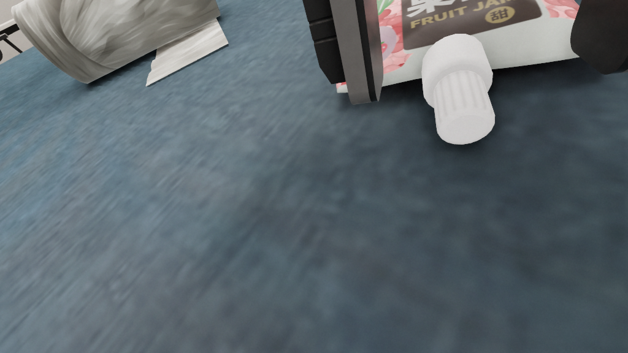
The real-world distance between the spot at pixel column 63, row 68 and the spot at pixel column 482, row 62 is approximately 29.2cm.
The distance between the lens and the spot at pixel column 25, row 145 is 18.4cm.
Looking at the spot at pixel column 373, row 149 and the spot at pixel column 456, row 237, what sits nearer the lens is the spot at pixel column 456, row 237.
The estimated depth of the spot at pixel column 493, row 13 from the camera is 8.4cm.
